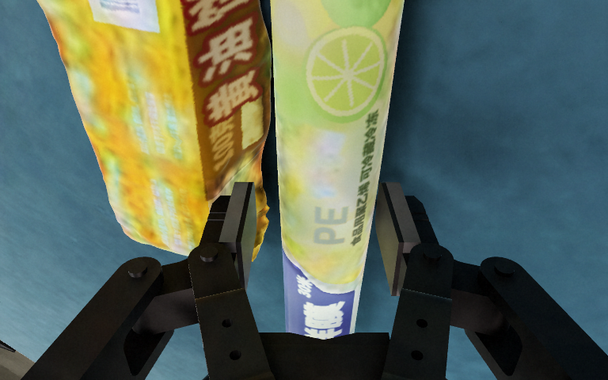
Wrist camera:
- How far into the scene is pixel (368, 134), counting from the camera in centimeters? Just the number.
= 14.4
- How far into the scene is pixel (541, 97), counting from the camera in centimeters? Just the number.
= 14.9
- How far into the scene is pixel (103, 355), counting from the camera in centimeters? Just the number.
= 10.6
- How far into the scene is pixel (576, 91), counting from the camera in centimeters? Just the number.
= 14.4
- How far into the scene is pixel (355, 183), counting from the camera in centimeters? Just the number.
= 15.5
